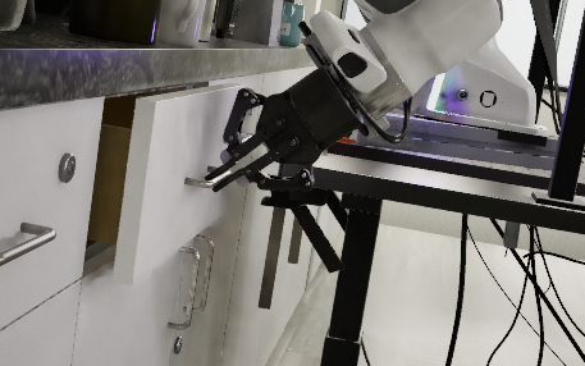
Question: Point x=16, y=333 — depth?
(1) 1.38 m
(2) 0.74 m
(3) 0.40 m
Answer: 2

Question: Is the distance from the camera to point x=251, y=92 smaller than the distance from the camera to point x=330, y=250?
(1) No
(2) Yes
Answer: 2

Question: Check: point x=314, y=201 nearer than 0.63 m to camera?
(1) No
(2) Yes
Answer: 1

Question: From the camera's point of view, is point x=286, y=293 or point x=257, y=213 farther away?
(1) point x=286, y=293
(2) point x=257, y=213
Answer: 1

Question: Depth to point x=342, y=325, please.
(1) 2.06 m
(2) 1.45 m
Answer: 2

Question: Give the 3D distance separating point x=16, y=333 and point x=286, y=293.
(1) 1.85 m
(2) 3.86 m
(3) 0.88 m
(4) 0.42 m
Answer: 1

